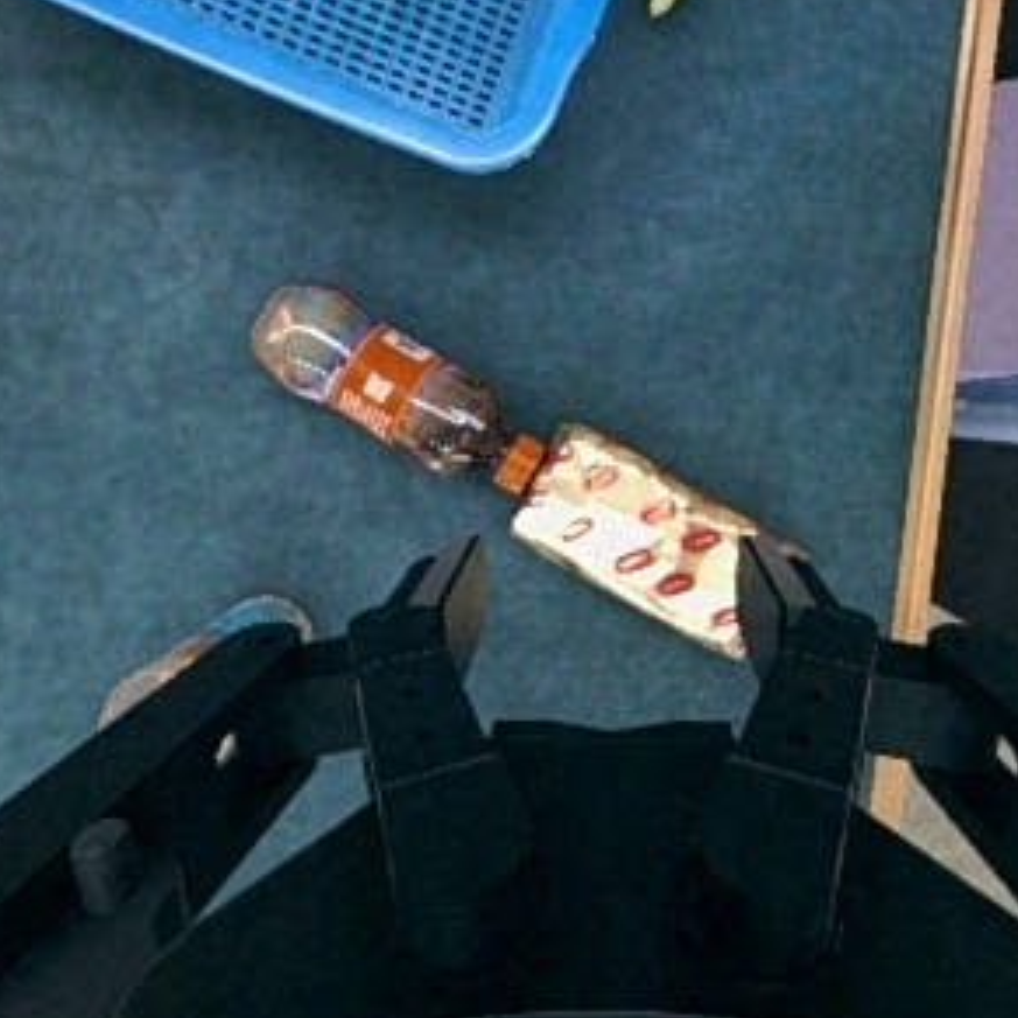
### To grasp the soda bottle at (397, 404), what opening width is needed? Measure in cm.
5.3 centimetres.

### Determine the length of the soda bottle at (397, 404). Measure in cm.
14.1 centimetres.

